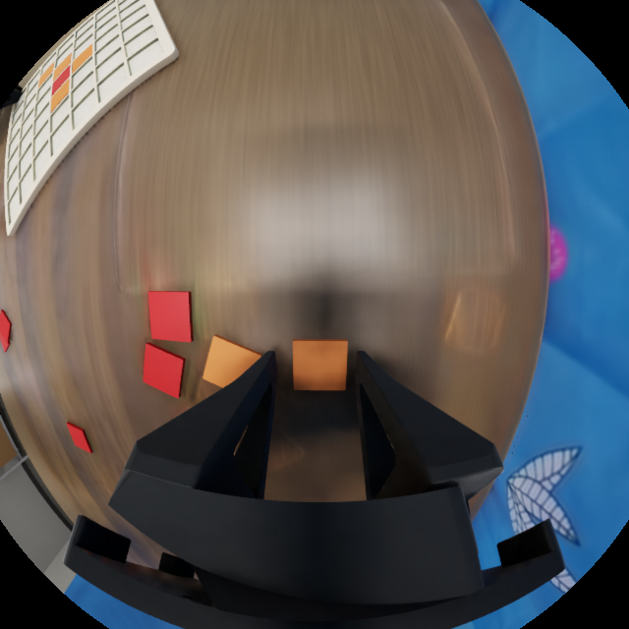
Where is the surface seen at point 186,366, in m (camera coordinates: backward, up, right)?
(-0.127, -0.028, -0.070)

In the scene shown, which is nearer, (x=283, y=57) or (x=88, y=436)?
(x=283, y=57)

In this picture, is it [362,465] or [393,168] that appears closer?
[393,168]

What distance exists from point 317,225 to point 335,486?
0.156 metres

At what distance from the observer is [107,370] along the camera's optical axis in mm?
130

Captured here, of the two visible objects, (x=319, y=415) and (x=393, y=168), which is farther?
(x=319, y=415)

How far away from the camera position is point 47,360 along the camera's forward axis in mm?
132

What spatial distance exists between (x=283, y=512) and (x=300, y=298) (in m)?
0.094

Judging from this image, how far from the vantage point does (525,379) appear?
0.126m

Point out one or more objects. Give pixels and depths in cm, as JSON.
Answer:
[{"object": "orange square tile", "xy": [310, 365], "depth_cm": 12.1}, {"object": "red square tile", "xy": [170, 369], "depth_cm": 12.4}, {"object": "white grid board", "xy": [145, 76], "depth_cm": 8.9}]

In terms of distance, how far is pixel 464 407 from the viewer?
0.130 m

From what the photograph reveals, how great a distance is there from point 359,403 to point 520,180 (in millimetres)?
154

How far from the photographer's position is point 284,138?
4.10 inches

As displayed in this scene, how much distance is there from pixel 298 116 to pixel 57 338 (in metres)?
0.224

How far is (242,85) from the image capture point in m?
0.097

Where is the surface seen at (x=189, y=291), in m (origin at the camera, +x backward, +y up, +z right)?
(-0.118, 0.012, -0.062)

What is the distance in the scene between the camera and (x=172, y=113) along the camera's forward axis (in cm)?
10.0

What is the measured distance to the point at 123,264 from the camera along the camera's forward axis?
4.61 inches
